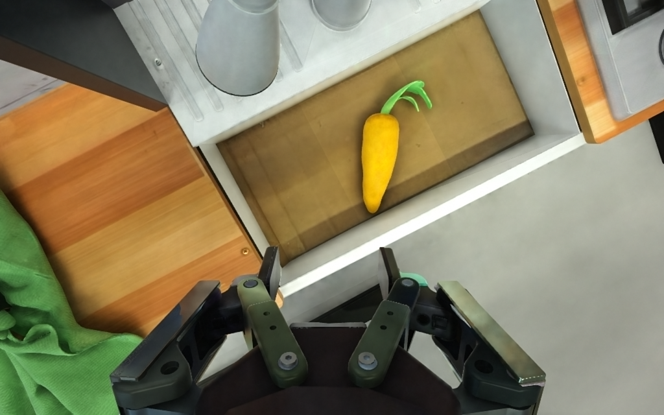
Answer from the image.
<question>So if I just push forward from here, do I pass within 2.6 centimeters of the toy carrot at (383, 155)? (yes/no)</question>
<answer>no</answer>
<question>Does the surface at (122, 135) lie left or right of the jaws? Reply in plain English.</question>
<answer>Confirmed: left.</answer>
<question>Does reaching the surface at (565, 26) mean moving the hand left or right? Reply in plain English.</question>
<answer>Right.</answer>
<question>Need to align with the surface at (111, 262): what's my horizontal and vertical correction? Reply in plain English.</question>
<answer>Slide 18.7 centimeters to the left and 4.6 centimeters down.</answer>
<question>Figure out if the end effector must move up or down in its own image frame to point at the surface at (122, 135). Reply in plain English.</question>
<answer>Up, in the camera frame.</answer>
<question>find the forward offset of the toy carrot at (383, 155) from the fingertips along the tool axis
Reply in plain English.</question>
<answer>It's 16.9 centimeters.</answer>
